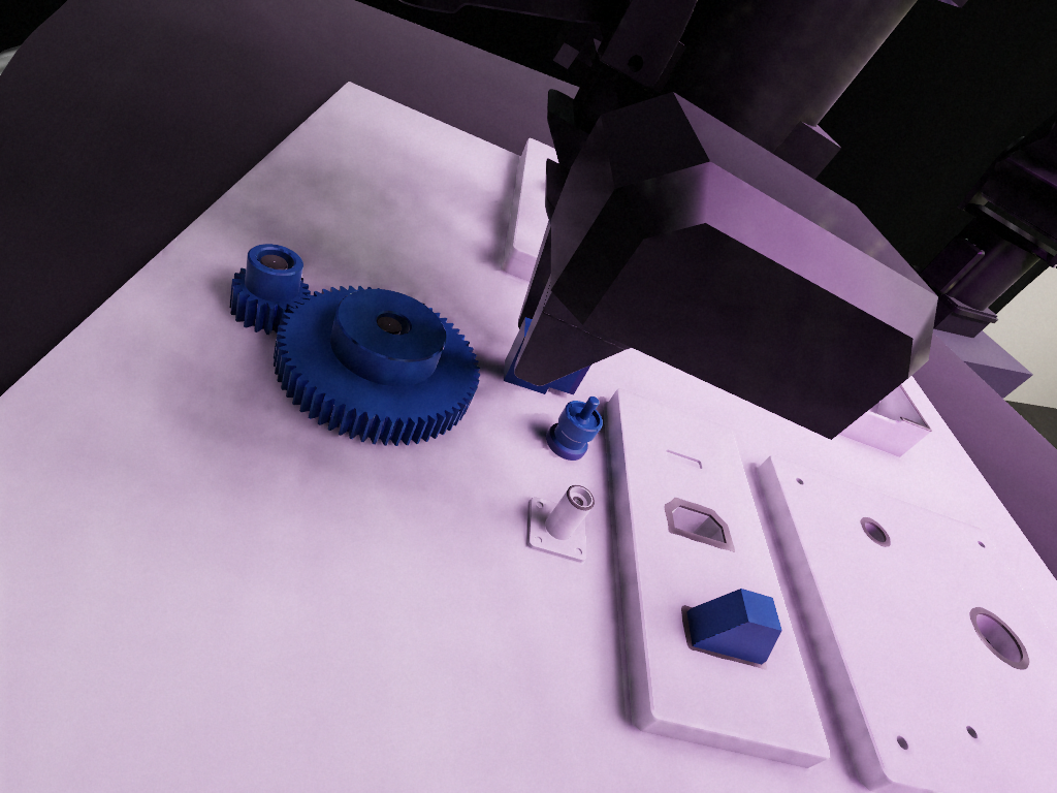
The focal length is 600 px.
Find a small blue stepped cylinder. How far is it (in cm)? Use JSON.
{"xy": [586, 422], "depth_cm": 19.2}
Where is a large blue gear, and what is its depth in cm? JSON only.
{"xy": [331, 378], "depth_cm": 16.7}
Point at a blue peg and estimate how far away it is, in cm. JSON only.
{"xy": [743, 637], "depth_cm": 14.8}
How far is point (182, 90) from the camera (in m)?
0.285
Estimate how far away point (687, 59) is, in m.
0.127
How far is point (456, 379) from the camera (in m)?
0.188
